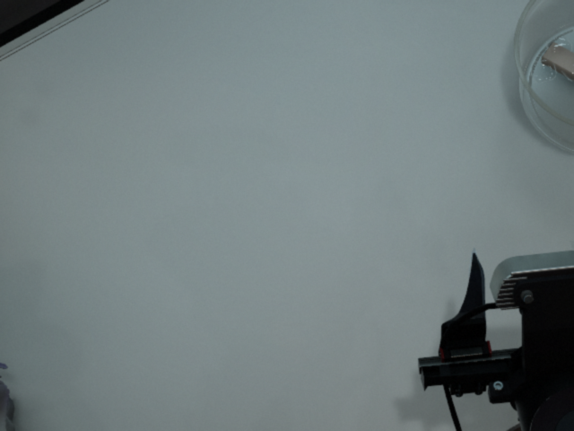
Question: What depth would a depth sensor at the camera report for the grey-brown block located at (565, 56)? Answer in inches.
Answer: around 36.8 inches

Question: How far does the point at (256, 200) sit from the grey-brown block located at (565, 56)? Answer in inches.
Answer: around 11.8 inches

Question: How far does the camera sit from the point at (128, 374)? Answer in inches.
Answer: around 36.2 inches

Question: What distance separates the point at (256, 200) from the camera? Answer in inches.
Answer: around 37.5 inches

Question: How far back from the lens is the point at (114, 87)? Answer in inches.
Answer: around 39.9 inches

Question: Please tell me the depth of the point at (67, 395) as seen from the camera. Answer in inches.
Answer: around 36.3 inches

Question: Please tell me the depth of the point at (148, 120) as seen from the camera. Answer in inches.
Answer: around 39.2 inches

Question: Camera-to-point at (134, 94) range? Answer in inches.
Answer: around 39.7 inches

